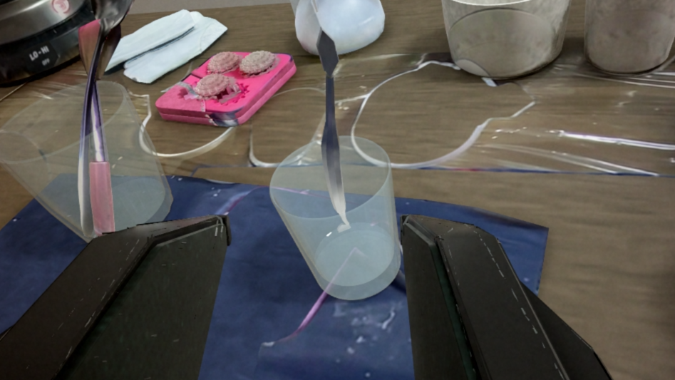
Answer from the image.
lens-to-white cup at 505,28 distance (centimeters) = 31.0
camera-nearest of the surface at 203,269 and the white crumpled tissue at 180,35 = surface at 203,269
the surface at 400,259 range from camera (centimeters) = 24.3
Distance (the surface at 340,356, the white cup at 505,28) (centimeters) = 22.3
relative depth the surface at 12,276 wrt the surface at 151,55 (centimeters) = -19.0
